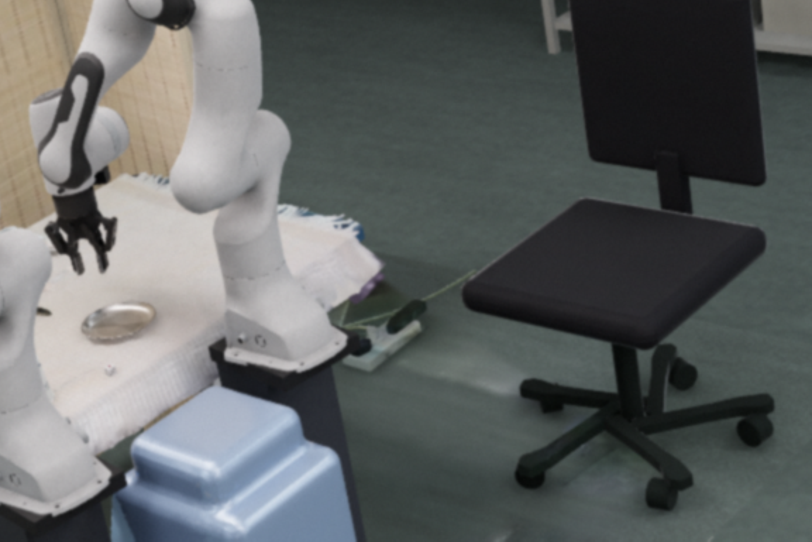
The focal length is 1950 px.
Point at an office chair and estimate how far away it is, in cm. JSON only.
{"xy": [678, 126], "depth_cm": 415.5}
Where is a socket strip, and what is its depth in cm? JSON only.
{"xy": [378, 345], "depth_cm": 486.1}
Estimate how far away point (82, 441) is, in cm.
301.9
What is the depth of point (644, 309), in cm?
385.4
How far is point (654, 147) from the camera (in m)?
4.223
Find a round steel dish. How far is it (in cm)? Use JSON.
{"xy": [116, 319], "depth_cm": 357.3}
